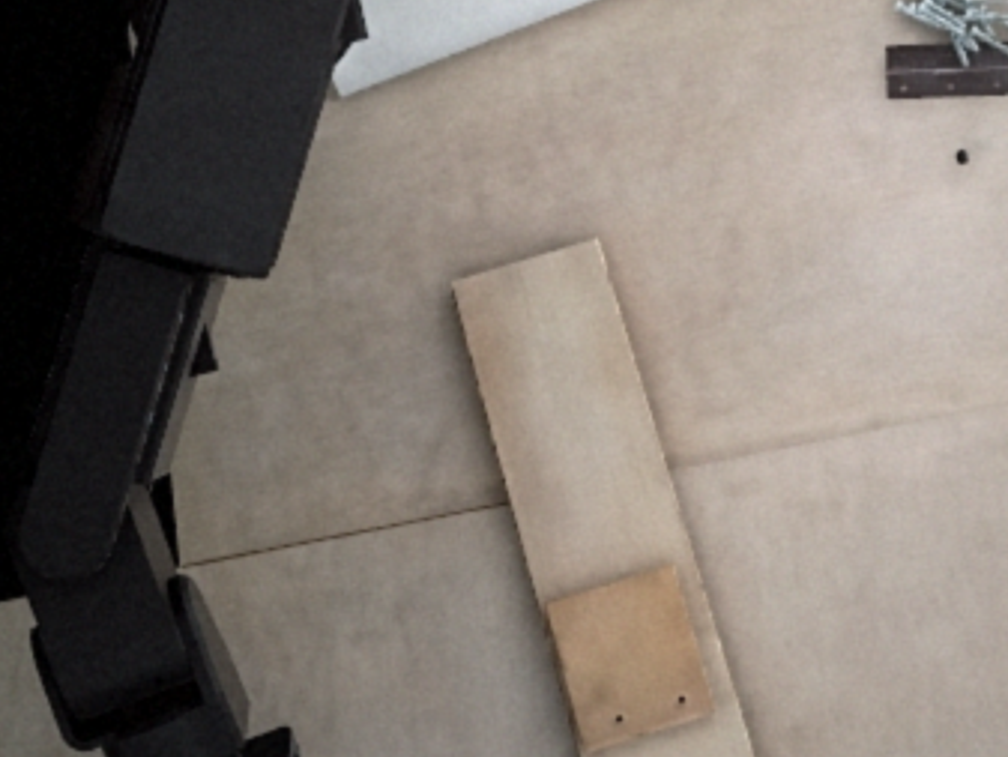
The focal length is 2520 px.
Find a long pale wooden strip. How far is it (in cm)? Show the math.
Position in the image: (551, 387)
Edges: (523, 553), (678, 507)
Span in the image = sqrt((678 - 523)**2 + (553 - 507)**2) = 162 px
True span ~ 8.3 cm
Depth = focal length * true span / span in the image = 2520 * 8.3 / 162 = 129.1 cm
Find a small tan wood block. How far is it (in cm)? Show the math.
Position in the image: (599, 632)
Edges: (607, 583), (651, 732)
Span in the image = sqrt((651 - 607)**2 + (732 - 583)**2) = 155 px
True span ~ 8.0 cm
Depth = focal length * true span / span in the image = 2520 * 8.0 / 155 = 130.1 cm
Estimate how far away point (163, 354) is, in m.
1.14
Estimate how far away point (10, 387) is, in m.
1.92
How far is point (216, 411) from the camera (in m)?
1.36
